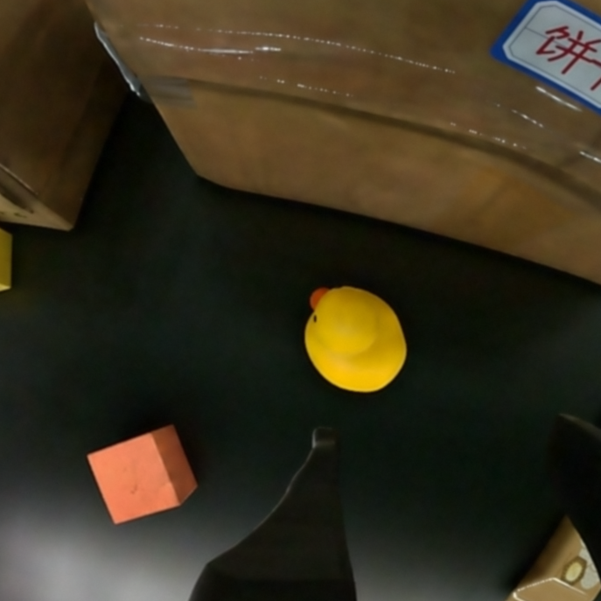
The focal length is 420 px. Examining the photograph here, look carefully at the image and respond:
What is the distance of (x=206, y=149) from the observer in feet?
0.59

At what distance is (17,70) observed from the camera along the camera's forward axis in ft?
0.41

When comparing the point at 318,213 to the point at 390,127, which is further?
the point at 318,213

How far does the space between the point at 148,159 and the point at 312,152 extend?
0.379 feet

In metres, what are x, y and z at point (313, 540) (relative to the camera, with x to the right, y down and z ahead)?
(0.002, 0.037, 0.058)

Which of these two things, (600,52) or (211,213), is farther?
(211,213)

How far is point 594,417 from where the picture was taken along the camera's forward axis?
20.2 centimetres

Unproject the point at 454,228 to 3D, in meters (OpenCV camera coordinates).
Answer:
(0.077, -0.037, 0.200)

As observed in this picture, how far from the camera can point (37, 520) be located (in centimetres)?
18.7

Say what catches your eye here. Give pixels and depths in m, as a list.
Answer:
- orange cube block (159, 485): 0.162 m
- yellow rubber duck (354, 331): 0.167 m

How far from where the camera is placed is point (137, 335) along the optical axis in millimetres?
208

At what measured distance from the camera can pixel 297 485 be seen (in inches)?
3.11

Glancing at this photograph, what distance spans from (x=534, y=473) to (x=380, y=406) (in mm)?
101

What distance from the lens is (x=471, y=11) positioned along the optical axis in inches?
2.80

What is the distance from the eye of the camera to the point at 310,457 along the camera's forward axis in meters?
0.09

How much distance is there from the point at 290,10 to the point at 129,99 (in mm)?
194

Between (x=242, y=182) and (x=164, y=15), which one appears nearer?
(x=164, y=15)

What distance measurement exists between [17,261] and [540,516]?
342mm
